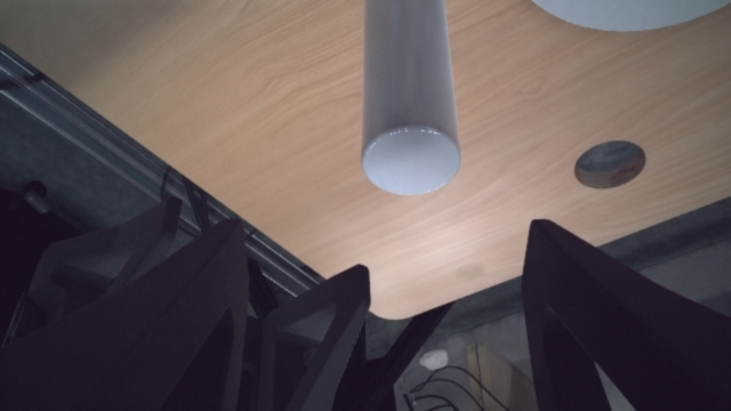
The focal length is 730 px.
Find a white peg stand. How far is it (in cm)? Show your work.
Position in the image: (401, 35)
Edge pixels: (362, 97), (454, 97)
Size in the image = 454 - 362 = 92 px
Real size ≈ 1.9 cm
Distance = focal length × real size / size in the image = 730 × 1.9 / 92 = 15.1 cm
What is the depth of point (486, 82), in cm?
46.5
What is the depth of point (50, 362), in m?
0.063
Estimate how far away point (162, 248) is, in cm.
18.1
